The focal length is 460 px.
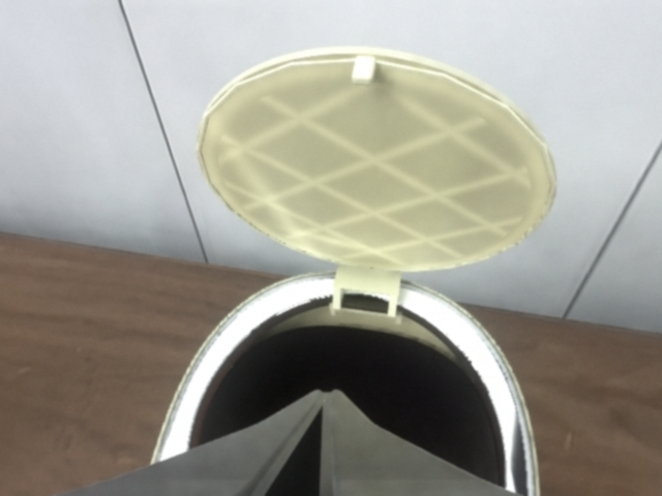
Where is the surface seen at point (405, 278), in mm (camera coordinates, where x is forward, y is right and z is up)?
(474, 78, -32)

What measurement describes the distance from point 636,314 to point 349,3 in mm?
375

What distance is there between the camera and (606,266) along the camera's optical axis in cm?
38.8

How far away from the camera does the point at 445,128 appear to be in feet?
0.335

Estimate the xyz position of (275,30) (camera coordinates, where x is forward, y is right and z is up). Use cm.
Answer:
(32.9, -3.9, 15.6)

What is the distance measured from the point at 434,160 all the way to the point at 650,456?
0.282m

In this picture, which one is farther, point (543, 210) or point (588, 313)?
point (588, 313)

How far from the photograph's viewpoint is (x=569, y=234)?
14.79 inches

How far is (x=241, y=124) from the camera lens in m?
0.114

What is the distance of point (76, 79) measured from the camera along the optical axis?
1.331 feet

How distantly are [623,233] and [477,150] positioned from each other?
1.062ft

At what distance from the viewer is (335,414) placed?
63mm

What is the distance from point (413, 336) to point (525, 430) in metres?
0.061

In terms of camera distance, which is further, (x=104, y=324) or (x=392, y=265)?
(x=104, y=324)

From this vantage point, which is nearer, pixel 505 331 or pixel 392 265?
pixel 392 265

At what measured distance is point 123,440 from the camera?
11.67 inches

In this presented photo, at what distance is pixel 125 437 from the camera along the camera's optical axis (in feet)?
0.977
